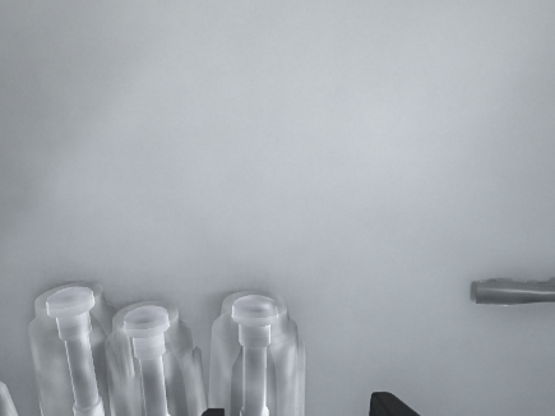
Q1. What distance is pixel <82, 294> from the camera at?
A1. 9.4 centimetres

Q2. Which is farther away in this picture, pixel <78, 289> or pixel <402, 405>?
A2. pixel <78, 289>

Q3. Judging from the image, how far is pixel <78, 289> from pixel <537, 296>?
A3. 9.1 centimetres

Q4. Tell me how far into the scene pixel <537, 296> sits, measured from the camera.
A4. 10.7 centimetres

Q5. What's the range from the camera to pixel <526, 291>?
A5. 10.7 centimetres

